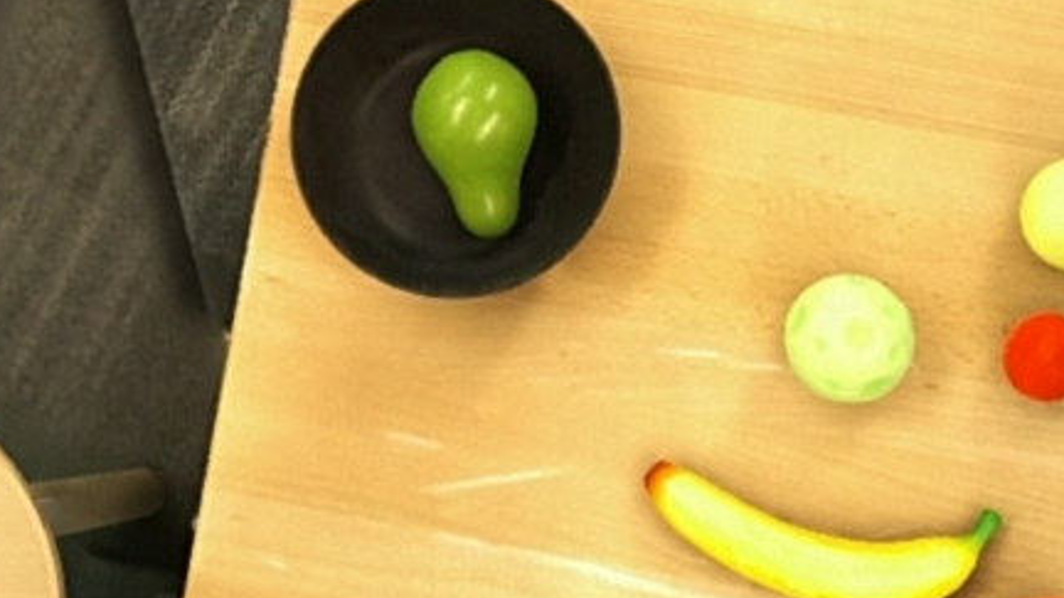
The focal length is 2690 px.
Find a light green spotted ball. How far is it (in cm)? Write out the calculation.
Location: (853, 360)
Endpoints: (786, 338), (913, 338)
Size in the image = 913 − 786 = 127 px
Real size ≈ 6.4 cm
Distance = focal length × real size / size in the image = 2690 × 6.4 / 127 = 135.6 cm
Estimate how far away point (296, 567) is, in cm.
139.9
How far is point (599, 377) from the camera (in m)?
1.416
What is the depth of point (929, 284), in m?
1.422
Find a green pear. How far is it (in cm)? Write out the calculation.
Location: (459, 99)
Endpoints: (455, 204), (488, 51)
Size in the image = √((488 − 455)² + (204 − 51)²) = 157 px
Real size ≈ 8.2 cm
Distance = focal length × real size / size in the image = 2690 × 8.2 / 157 = 140.5 cm
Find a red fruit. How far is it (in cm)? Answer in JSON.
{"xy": [1040, 353], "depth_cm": 136.3}
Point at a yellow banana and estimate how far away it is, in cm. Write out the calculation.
Location: (772, 559)
Endpoints: (670, 523), (969, 568)
Size in the image = √((969 − 670)² + (568 − 523)²) = 302 px
Real size ≈ 15.3 cm
Distance = focal length × real size / size in the image = 2690 × 15.3 / 302 = 136.3 cm
